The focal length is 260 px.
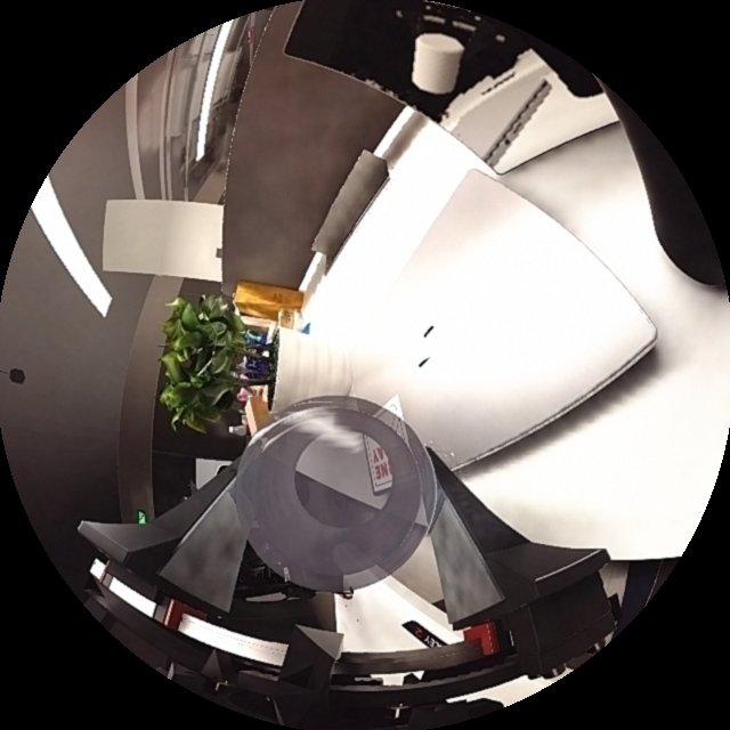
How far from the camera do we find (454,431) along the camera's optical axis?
192mm

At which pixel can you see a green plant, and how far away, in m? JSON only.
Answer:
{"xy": [207, 375], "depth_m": 0.371}

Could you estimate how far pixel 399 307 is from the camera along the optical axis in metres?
0.288

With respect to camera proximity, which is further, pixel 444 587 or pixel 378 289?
pixel 378 289

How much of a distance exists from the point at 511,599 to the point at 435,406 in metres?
0.188

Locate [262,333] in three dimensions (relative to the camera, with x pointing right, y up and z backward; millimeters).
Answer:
(-428, 132, -1007)

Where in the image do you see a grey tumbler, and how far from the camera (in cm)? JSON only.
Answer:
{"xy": [374, 479], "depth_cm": 7.6}

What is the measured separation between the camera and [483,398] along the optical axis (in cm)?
17.1

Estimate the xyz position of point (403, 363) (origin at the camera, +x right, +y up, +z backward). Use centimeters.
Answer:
(4.1, 0.2, -27.1)

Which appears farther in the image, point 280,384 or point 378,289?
point 378,289

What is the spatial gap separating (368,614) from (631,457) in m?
0.438

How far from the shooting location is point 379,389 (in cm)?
31.1

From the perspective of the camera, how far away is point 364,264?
46.1 cm

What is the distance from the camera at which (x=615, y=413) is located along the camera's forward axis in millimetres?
97

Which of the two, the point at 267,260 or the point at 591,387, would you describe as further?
the point at 267,260

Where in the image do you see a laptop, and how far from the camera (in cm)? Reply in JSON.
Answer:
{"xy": [434, 351], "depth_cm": 22.7}

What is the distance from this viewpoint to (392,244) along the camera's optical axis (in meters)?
0.368

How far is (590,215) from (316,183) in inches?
23.78

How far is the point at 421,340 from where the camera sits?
0.246m

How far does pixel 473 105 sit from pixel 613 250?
152 millimetres
